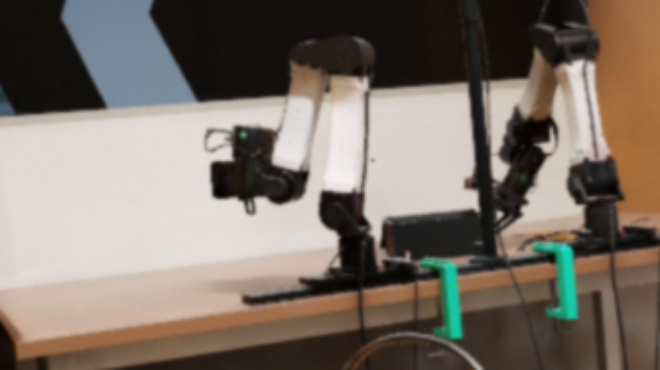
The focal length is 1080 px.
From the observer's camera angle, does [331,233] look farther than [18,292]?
Yes

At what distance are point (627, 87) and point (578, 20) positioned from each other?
28.2cm

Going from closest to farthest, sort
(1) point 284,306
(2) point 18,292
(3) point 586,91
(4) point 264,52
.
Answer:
(1) point 284,306
(3) point 586,91
(2) point 18,292
(4) point 264,52

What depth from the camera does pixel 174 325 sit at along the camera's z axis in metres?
1.675

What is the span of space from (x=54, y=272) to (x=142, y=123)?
0.394 metres

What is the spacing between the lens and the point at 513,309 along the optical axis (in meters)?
2.900

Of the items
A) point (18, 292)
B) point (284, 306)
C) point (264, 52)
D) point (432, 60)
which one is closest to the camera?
point (284, 306)

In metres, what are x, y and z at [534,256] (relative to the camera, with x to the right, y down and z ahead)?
(0.368, 0.129, 1.930)

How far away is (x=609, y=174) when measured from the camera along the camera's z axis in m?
2.015

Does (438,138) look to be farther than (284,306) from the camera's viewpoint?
Yes

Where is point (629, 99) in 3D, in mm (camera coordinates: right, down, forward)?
(777, -222, 2798)

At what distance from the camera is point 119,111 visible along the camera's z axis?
250.9cm

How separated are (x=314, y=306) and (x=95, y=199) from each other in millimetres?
864

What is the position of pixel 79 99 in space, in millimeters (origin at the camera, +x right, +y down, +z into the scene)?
(-574, -196, 2476)

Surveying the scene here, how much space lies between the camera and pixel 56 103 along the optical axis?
2456 millimetres

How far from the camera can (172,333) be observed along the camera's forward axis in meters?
1.674

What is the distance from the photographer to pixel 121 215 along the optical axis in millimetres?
2460

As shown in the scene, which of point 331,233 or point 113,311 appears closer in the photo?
point 113,311

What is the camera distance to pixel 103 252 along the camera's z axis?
8.017 feet

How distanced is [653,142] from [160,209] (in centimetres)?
124.2

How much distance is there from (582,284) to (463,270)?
0.266 meters

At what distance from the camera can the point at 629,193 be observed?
111.55 inches

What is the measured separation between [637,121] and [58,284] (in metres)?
1.498
